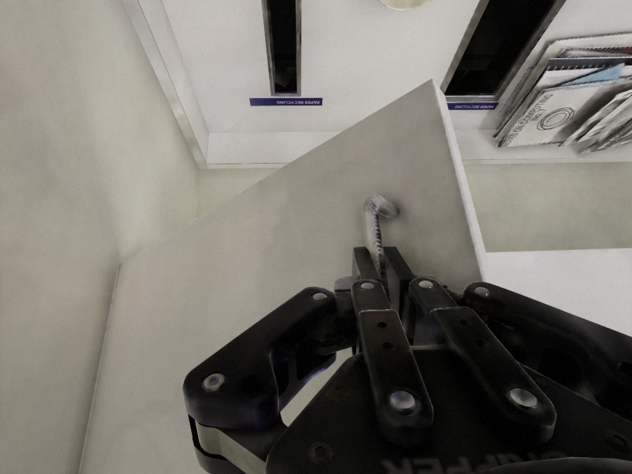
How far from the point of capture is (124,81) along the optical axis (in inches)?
20.30

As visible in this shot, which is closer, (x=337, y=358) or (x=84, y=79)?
(x=337, y=358)

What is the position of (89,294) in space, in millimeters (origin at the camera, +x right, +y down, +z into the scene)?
(-269, 68, 415)

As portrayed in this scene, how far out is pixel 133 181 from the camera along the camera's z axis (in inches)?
21.03

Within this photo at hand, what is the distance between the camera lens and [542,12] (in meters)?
0.69

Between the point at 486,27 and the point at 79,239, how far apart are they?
46.80 inches

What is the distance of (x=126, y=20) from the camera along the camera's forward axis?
529 millimetres

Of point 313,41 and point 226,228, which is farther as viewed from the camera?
point 313,41

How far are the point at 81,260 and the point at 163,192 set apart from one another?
277 mm

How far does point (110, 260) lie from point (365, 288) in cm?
44.5

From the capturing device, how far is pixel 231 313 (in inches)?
10.69

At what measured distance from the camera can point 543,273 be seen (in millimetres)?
482

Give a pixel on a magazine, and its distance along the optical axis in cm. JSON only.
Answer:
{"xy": [620, 123], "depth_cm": 83.5}

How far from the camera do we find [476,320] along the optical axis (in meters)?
0.10

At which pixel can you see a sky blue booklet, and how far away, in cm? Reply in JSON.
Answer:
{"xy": [610, 74], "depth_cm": 73.4}

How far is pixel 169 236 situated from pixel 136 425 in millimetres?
185

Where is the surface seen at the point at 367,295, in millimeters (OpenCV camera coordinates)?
(18, 20, 121)

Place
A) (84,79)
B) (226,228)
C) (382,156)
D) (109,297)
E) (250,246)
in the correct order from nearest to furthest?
(382,156) → (250,246) → (226,228) → (84,79) → (109,297)

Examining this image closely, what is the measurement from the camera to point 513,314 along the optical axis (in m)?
0.11
